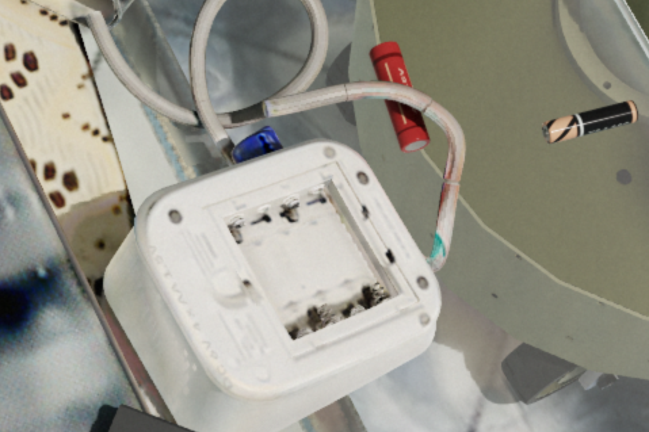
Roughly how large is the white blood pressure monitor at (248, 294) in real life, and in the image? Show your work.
True size ≈ 12.2 cm
Edges: (138, 355), (396, 213)
Size in the image = √((396 − 138)² + (355 − 213)²) = 294 px
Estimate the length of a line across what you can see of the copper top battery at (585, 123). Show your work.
True size ≈ 4.6 cm
Edges: (542, 134), (638, 110)
Size in the image = √((638 − 542)² + (134 − 110)²) = 99 px
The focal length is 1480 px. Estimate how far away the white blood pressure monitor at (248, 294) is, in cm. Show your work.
Depth = focal length × true size ÷ size in the image = 1480 × 12.2 ÷ 294 = 61.4 cm
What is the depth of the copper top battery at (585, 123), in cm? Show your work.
Depth = focal length × true size ÷ size in the image = 1480 × 4.6 ÷ 99 = 68.8 cm
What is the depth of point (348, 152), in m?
0.62
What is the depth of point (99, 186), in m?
0.65
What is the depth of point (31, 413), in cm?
43.5
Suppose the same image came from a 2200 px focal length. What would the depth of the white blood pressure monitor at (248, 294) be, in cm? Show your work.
Depth = focal length × true size ÷ size in the image = 2200 × 12.2 ÷ 294 = 91.3 cm
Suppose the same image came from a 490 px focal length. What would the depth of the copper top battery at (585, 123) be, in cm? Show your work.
Depth = focal length × true size ÷ size in the image = 490 × 4.6 ÷ 99 = 22.8 cm
